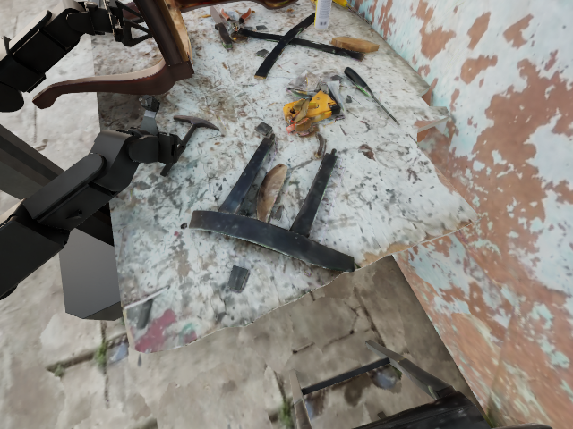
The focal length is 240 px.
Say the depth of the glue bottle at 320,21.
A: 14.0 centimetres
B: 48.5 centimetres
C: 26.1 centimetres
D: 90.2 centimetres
D
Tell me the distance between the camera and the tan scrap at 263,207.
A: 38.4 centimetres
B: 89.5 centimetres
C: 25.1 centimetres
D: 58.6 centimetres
D
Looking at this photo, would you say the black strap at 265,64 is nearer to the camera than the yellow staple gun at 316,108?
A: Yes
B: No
B
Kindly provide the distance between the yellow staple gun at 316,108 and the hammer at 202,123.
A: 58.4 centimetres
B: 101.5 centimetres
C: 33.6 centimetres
C
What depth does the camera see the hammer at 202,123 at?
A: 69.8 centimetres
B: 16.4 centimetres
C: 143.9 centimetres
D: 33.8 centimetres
A
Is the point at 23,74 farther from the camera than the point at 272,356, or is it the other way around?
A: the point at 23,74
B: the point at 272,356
B
